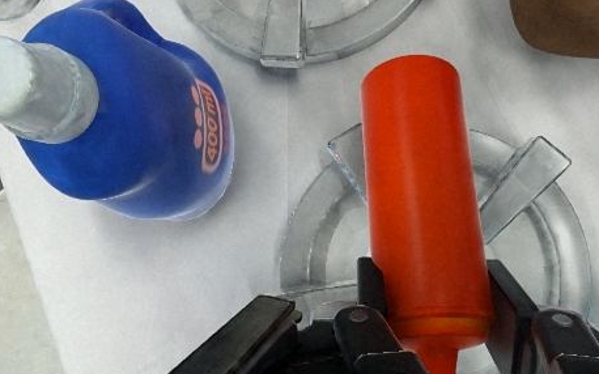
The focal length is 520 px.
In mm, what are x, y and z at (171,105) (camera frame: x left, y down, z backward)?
(40, -25, -165)

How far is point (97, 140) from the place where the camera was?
147 mm

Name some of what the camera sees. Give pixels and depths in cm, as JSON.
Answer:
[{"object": "blue bottle", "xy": [188, 157], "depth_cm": 17.8}, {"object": "orange bottle", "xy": [427, 113], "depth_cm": 16.2}]

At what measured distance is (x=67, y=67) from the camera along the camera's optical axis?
13.4 centimetres

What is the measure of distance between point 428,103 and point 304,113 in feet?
0.280

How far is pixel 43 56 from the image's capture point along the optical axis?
0.126 meters

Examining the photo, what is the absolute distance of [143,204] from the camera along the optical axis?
183 mm

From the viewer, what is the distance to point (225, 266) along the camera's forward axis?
0.242 metres

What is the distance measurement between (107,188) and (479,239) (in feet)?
0.361

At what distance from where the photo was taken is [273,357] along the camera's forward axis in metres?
0.107

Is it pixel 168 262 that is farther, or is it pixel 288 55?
pixel 168 262

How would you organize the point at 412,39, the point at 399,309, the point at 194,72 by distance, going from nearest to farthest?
the point at 399,309
the point at 194,72
the point at 412,39

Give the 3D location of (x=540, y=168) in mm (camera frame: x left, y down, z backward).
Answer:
(-94, -7, -200)

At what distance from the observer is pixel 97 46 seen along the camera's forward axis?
0.147 m

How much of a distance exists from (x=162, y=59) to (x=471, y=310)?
0.119 meters

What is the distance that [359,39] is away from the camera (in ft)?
0.742

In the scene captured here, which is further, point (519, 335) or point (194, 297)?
point (194, 297)

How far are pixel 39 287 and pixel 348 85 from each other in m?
0.174
